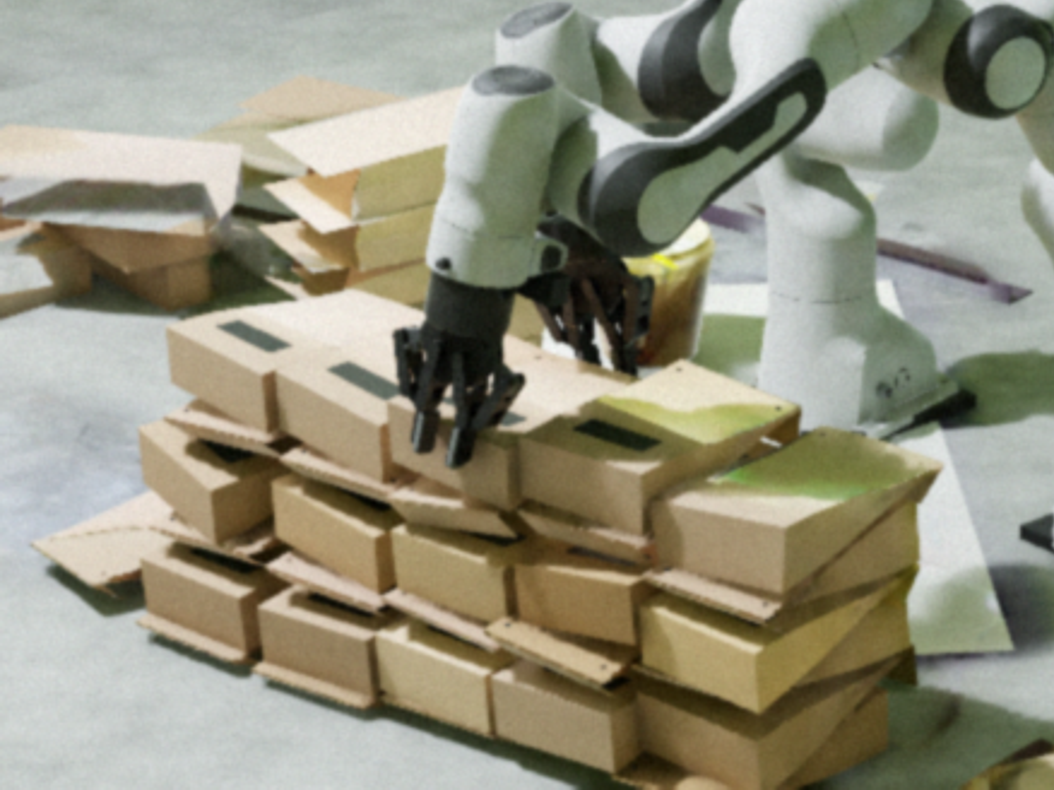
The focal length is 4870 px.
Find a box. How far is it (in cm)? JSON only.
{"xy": [792, 531], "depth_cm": 406.0}
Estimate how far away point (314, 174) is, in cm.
488.8
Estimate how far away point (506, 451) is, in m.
4.184
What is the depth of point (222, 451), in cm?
446.5
